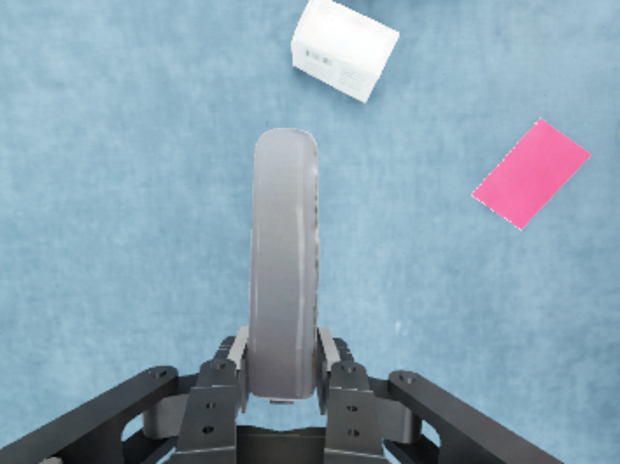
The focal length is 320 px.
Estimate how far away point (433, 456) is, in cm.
9.8
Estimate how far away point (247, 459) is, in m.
0.071
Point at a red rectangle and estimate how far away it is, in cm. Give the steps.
Pixel: (533, 163)
Edges: (497, 212), (565, 136)
Span in pixels = √((565 - 497)² + (212 - 136)²) = 102 px
Real span ≈ 7.1 cm
Distance from the camera = focal length × real span / span in pixels = 320 × 7.1 / 102 = 22.3 cm
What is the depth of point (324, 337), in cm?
14.0
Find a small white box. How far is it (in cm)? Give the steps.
Pixel: (328, 55)
Edges: (297, 27), (383, 68)
Span in pixels = √((383 - 297)² + (68 - 27)²) = 95 px
Real span ≈ 5.7 cm
Distance from the camera = focal length × real span / span in pixels = 320 × 5.7 / 95 = 19.2 cm
